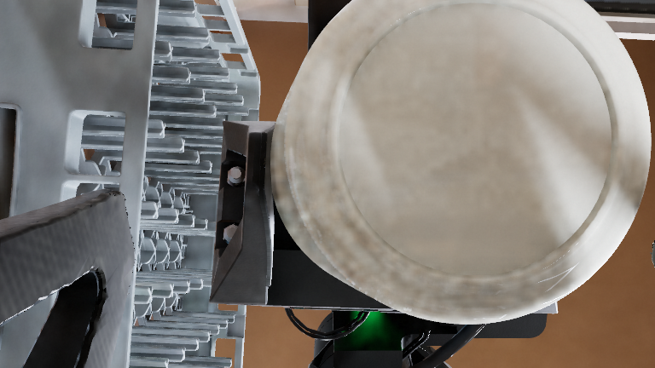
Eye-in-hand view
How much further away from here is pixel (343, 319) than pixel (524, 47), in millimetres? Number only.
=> 236
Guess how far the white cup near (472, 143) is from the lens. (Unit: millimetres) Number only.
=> 87
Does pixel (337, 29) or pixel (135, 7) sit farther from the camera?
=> pixel (135, 7)
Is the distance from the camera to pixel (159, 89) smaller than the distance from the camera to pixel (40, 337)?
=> nope
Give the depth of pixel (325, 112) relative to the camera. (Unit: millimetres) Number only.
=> 87
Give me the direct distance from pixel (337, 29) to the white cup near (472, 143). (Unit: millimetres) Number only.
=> 26
